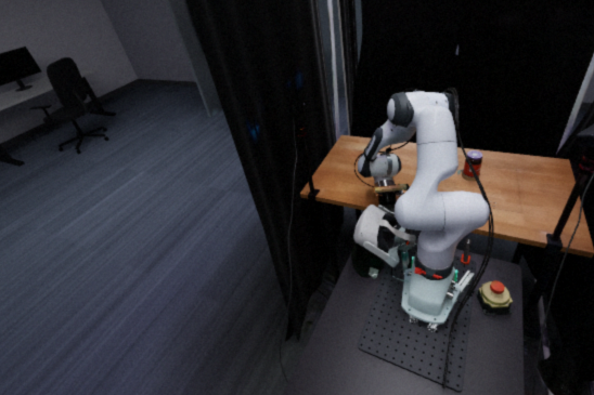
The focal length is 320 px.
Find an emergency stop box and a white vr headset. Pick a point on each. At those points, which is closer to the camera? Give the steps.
Emergency stop box: at (500, 304), depth ≈ 99.2 cm
White vr headset: at (370, 223), depth ≈ 111.0 cm
Compare the depths: 99.2 < 111.0
Closer: emergency stop box
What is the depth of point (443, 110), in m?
0.882
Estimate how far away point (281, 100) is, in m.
1.404
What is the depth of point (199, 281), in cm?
229.6
